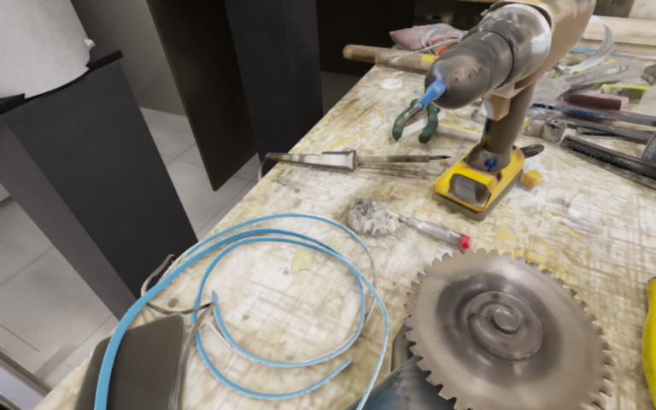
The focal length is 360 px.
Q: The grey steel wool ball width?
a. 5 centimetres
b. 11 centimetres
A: a
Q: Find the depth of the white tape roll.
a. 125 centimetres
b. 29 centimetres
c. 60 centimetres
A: c
